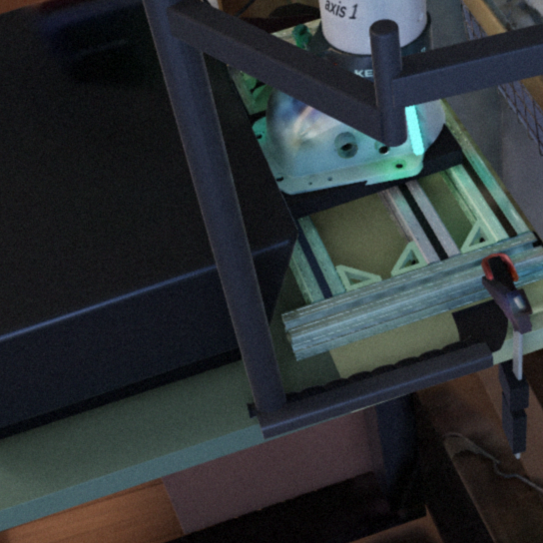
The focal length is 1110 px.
<question>delta depth the spot at pixel (238, 529) vs the spot at pixel (479, 157)?</question>
<answer>0.63 m.</answer>
<question>If I'm looking through this camera, how far away is the spot at pixel (269, 270)?</question>
<answer>1.04 m.</answer>
<question>How far is the spot at pixel (403, 75) from me, looking through this camera?</question>
<answer>0.61 m.</answer>
<question>Q: distance between the spot at pixel (109, 499) and the spot at pixel (238, 529)?</question>
<answer>0.31 m.</answer>
